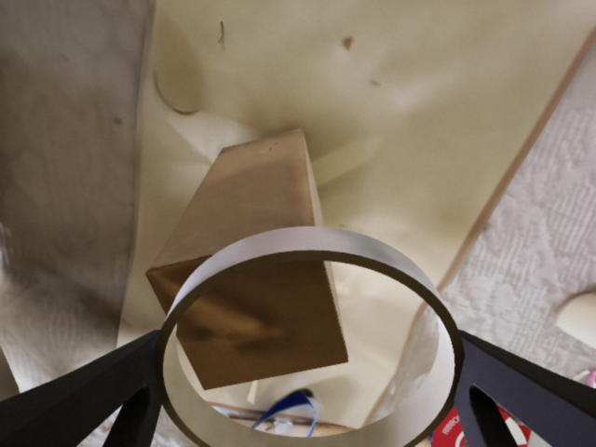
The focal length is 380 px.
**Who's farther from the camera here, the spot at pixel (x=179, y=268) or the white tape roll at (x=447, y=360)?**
spot at pixel (x=179, y=268)

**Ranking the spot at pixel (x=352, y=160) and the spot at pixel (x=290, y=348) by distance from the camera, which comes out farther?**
spot at pixel (x=352, y=160)

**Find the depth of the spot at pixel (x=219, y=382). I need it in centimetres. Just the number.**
16.0

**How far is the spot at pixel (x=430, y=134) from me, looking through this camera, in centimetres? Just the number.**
29.0

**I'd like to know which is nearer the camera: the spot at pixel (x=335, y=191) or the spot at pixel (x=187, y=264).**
spot at pixel (x=187, y=264)

